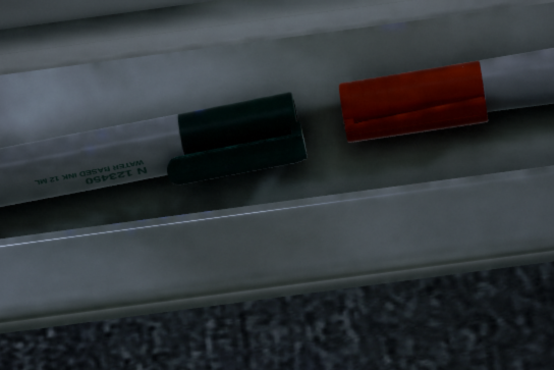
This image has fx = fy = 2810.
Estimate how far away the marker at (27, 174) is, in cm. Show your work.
True size ≈ 1.7 cm
Endpoints: (21, 143), (32, 200)
Size in pixels = √((32 - 21)² + (200 - 143)²) = 58 px
Depth = focal length · true size / size in pixels = 2810 · 1.7 / 58 = 82.4 cm
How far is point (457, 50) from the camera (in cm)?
84.7
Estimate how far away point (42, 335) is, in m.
1.514
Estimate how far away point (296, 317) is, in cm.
150.4
